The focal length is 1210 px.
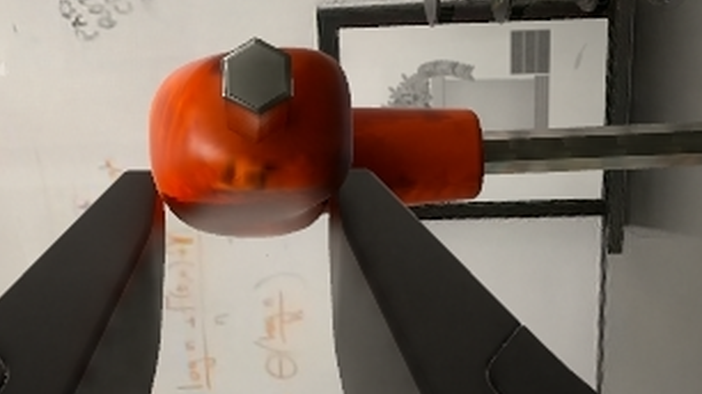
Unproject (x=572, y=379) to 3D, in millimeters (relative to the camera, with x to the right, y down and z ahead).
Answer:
(16, 13, 92)

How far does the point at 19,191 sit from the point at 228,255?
0.267m

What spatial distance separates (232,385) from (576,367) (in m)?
0.439

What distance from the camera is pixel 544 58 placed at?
135.7cm

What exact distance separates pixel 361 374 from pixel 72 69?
1.313m

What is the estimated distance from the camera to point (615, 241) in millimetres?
1422

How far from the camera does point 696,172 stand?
4.787 feet

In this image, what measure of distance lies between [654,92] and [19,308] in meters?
1.373

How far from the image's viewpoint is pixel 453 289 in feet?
0.342

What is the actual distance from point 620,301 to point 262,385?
462 mm

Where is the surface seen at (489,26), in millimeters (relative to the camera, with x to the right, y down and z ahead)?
(152, -189, 1343)

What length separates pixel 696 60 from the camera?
4.587ft

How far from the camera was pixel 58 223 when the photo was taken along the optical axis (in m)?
1.460

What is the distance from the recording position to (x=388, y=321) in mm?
100

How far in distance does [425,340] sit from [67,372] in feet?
0.091

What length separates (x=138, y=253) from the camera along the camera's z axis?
0.109 metres

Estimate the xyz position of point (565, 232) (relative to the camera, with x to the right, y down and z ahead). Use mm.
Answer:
(257, 42, 1487)

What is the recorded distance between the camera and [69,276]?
0.341 ft
